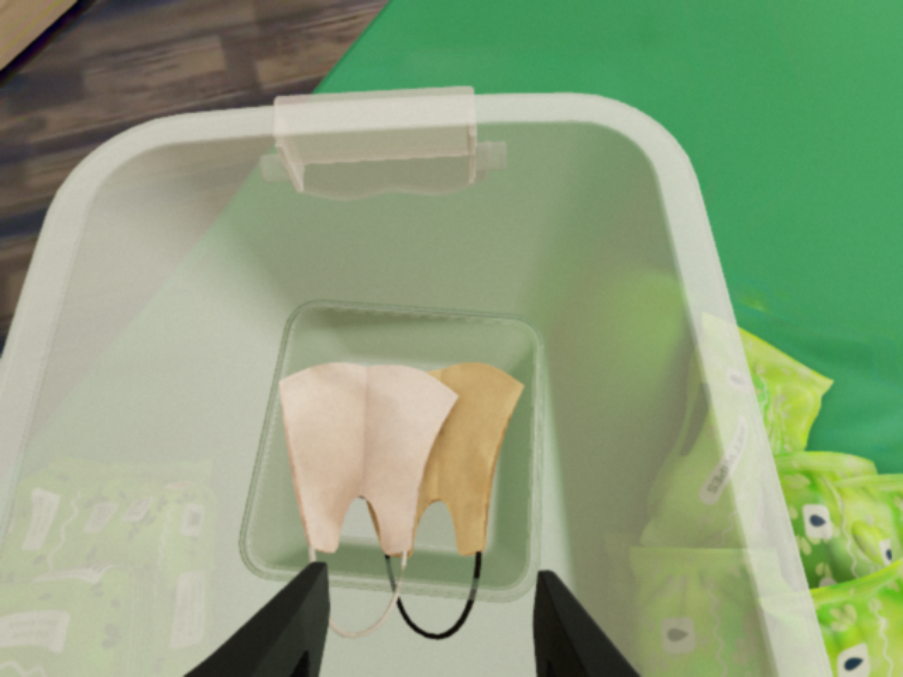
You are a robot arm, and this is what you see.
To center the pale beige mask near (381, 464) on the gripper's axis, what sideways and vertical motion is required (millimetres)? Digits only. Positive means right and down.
[-40, +92]

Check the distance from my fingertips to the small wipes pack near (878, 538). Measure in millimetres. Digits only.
293

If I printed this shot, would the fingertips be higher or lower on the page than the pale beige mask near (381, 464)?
lower

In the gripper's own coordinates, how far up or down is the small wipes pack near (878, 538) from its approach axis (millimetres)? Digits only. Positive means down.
+113

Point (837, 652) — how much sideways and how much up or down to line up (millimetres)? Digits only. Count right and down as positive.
[+166, +119]

